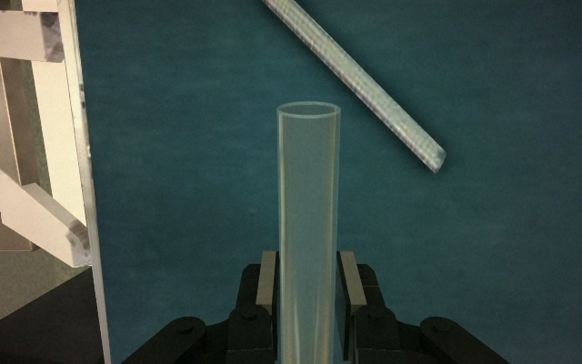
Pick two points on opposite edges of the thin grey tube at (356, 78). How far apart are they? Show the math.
Physical span ≈ 1.4 cm
Edge pixels: (348, 87), (364, 71)
Apparent span = sqrt((364 - 348)^2 + (87 - 71)^2) = 23 px
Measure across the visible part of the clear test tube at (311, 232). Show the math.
Physical span ≈ 2.0 cm
Edge pixels: (279, 232), (337, 232)
Apparent span = 337 - 279 = 58 px
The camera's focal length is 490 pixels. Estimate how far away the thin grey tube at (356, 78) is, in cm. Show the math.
Depth = focal length * physical span / apparent span = 490 * 1.4 / 23 = 29.8 cm
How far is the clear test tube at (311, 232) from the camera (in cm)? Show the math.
Depth = focal length * physical span / apparent span = 490 * 2.0 / 58 = 16.9 cm
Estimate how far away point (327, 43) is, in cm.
30.4
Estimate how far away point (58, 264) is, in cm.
129.9
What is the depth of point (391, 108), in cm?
30.3
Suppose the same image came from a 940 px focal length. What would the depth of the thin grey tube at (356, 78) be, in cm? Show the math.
Depth = focal length * physical span / apparent span = 940 * 1.4 / 23 = 57.2 cm
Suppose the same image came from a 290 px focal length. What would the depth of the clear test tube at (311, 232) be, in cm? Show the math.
Depth = focal length * physical span / apparent span = 290 * 2.0 / 58 = 10.0 cm
